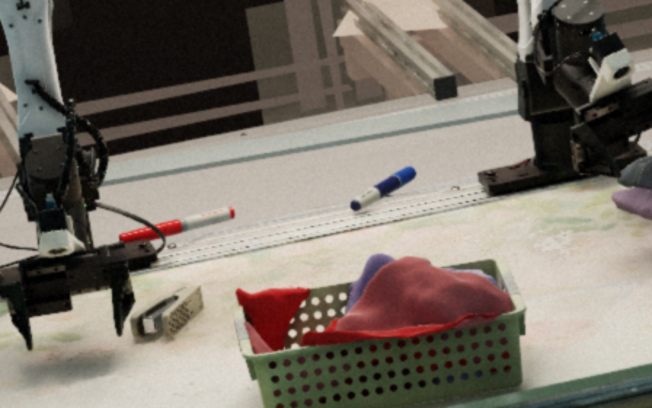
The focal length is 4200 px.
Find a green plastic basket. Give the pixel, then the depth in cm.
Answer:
(258, 366), 429.7 cm

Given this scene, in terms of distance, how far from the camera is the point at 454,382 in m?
4.318

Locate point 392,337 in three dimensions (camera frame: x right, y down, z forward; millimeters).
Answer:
(67, 135, 4267)

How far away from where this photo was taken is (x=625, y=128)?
475.1 centimetres

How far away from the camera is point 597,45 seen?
15.353 feet

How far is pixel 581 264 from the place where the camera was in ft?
15.459

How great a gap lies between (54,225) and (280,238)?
483mm

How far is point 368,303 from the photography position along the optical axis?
4367 millimetres

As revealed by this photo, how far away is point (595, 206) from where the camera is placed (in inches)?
193.94

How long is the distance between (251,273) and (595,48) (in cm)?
50.2

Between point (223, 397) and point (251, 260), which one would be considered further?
point (251, 260)

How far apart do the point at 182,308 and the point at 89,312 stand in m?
0.155

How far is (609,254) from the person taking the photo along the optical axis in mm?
4734

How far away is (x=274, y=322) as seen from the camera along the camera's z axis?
4.468 metres

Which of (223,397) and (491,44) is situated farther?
(491,44)

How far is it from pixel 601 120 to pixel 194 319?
20.20 inches

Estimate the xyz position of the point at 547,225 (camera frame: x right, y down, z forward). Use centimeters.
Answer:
(25.8, 2.5, 488.1)

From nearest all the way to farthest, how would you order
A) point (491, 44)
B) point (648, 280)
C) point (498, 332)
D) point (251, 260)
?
point (498, 332), point (648, 280), point (251, 260), point (491, 44)
